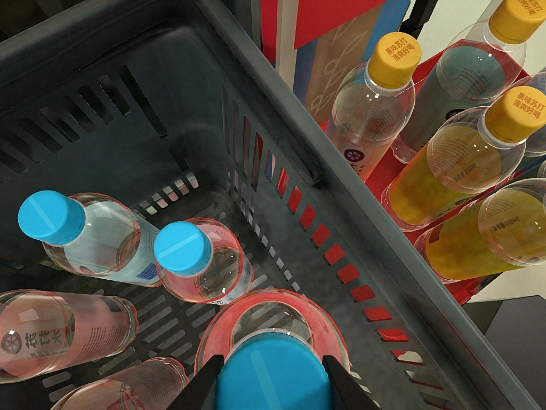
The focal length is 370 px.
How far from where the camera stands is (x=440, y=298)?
0.165 m

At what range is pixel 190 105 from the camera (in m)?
0.303

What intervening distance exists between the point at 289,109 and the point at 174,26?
0.108 metres

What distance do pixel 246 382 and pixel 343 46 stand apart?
0.373m

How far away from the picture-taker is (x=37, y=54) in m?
0.211

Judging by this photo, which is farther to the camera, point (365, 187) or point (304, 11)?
point (304, 11)

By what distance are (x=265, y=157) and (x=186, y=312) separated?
9.37 inches

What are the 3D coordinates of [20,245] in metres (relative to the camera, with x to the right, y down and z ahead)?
(-0.224, 0.036, 0.325)

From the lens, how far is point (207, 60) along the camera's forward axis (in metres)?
0.239

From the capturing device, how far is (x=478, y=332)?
162mm

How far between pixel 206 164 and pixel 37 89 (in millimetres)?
182

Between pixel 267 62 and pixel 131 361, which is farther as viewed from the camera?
pixel 131 361

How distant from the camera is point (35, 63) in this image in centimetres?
20.9

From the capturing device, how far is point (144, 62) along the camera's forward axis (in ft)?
0.823

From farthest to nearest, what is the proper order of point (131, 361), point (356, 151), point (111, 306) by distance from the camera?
point (131, 361)
point (111, 306)
point (356, 151)

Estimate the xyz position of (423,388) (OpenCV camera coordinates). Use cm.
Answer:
(8.7, 10.6, 21.2)

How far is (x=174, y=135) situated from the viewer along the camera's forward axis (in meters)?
0.327
